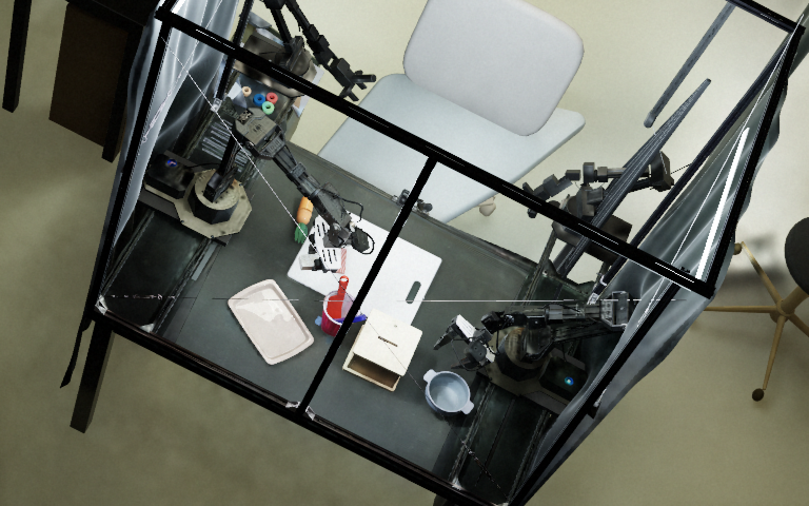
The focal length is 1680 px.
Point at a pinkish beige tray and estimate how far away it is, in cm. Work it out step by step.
Position in the image: (271, 323)
Opposite edges: (248, 287), (293, 355)
Size in pixels = sqrt((293 - 248)^2 + (355 - 287)^2) = 82 px
Real size ≈ 22.5 cm
Depth = focal length * real size / size in pixels = 1680 * 22.5 / 82 = 461.0 cm
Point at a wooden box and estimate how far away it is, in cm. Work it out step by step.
Position in the image: (378, 362)
Opposite edges: (368, 382), (397, 319)
Size in pixels = sqrt((397 - 368)^2 + (382 - 319)^2) = 69 px
Real size ≈ 18.5 cm
Depth = focal length * real size / size in pixels = 1680 * 18.5 / 69 = 450.4 cm
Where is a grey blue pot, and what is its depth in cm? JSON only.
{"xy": [449, 399], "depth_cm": 451.4}
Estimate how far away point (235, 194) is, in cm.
451.4
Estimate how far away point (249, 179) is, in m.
4.685
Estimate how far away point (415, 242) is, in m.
4.729
